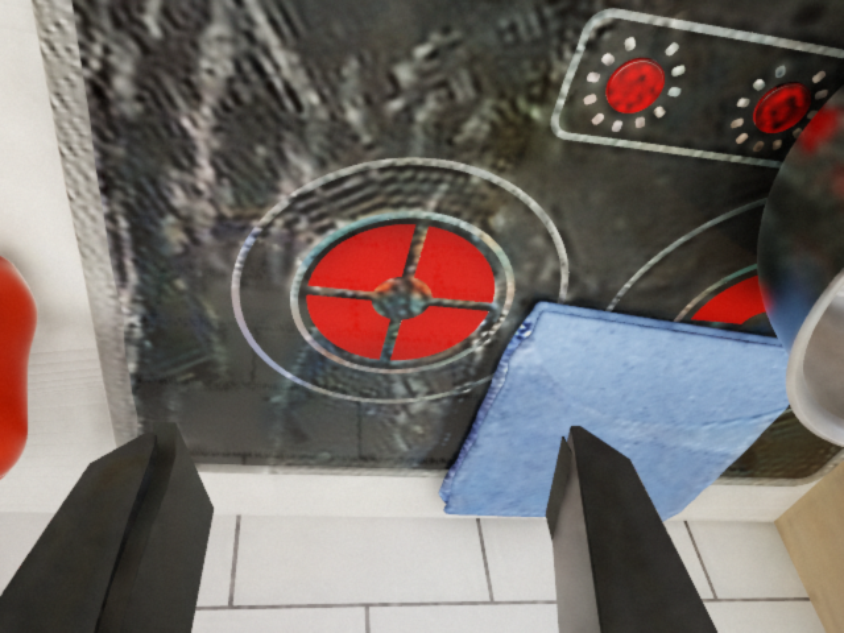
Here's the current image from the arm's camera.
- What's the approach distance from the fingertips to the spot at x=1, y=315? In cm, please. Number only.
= 5.0
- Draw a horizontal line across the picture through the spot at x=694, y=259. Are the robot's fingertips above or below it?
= Below
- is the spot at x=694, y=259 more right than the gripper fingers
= Yes
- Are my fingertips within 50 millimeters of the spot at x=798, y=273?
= No
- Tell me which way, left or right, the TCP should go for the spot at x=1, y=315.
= left
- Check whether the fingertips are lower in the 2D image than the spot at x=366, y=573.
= No
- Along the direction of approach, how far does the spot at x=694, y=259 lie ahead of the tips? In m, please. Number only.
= 0.085
